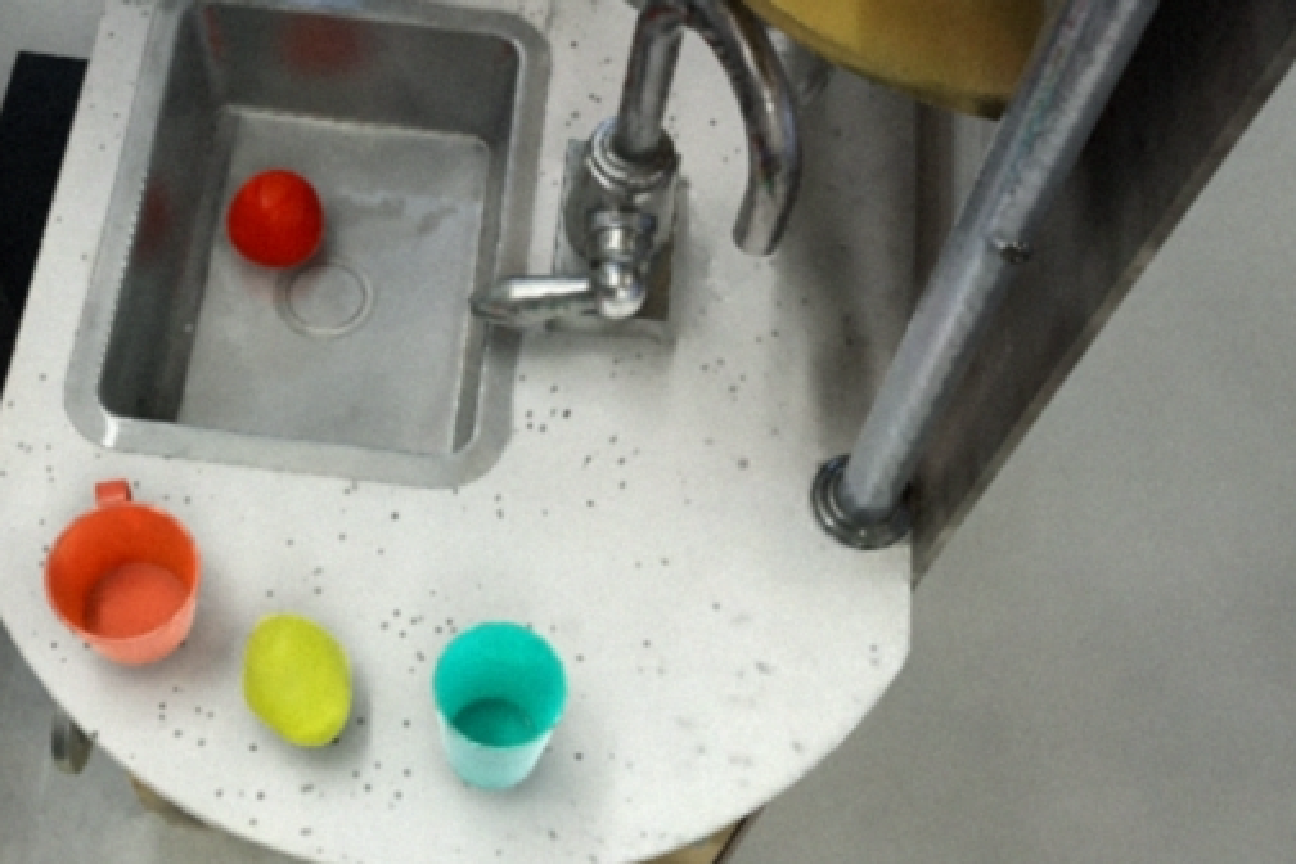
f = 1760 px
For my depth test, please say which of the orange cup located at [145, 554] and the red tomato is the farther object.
The red tomato, it's more distant.

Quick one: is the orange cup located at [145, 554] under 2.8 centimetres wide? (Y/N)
N.

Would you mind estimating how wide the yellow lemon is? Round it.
It measures about 4 centimetres.

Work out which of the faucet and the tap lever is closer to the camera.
The faucet.

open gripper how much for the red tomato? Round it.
5 centimetres wide.

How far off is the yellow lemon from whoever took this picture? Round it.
I'd estimate 66 centimetres.

